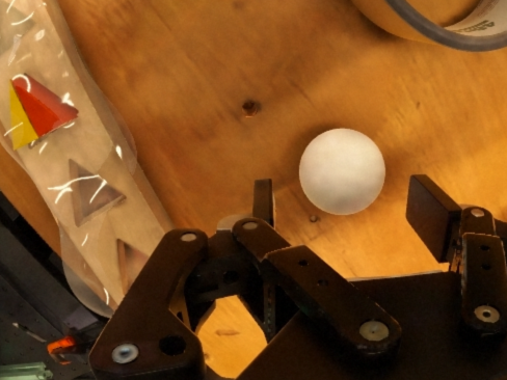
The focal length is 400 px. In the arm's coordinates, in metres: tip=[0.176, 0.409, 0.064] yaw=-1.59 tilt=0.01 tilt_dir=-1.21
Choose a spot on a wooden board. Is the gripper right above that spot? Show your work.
Wooden board: at (50, 123)
Spot straight below the gripper: (327, 162)
Error right in the image ≈ -0.127 m
Error up in the image ≈ 0.036 m
Image right, in the arm's axes = (cos(yaw), sin(yaw)) = (cos(-1.59), sin(-1.59)) = (-0.019, -1.000)
Image up, in the arm's axes = (-sin(yaw), cos(yaw)) = (1.000, -0.019)
Move = error right * image right + error up * image up = -0.127 * (-0.019, -1.000) + 0.036 * (1.000, -0.019) = (0.038, 0.126) m
Target = tip + move = (0.176, 0.409) + (0.038, 0.126) = (0.214, 0.535) m
Distance to move = sqrt(0.038^2 + 0.126^2) = 0.132 m
Lined up (within 0.02 m)? 0.132 >= 0.02, so no
